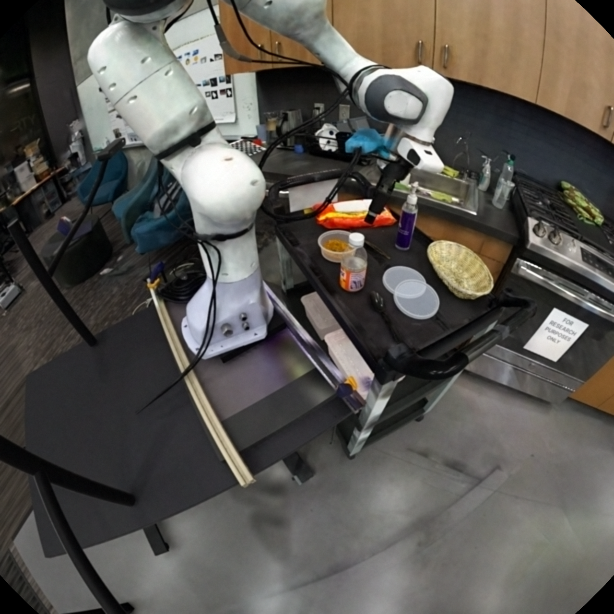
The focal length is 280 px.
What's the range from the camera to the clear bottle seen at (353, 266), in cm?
The range from the camera to the clear bottle seen at (353, 266) is 63.2 cm.
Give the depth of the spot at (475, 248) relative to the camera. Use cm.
In camera coordinates, the spot at (475, 248) has a depth of 98.0 cm.
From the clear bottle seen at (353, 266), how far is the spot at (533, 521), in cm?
The estimated distance from the spot at (533, 521) to the clear bottle seen at (353, 266) is 153.3 cm.
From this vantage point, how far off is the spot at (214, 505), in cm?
The scene depth at the spot at (214, 505) is 98.4 cm.
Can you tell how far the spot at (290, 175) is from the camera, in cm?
Seen from the camera, the spot at (290, 175) lies at a depth of 117.0 cm.
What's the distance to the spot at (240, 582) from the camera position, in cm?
The camera sees the spot at (240, 582) at a depth of 73.7 cm.
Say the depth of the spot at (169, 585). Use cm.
From the viewpoint of this photo, the spot at (169, 585) is 67.9 cm away.
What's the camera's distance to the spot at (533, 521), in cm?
The z-distance from the camera to the spot at (533, 521) is 76.2 cm.
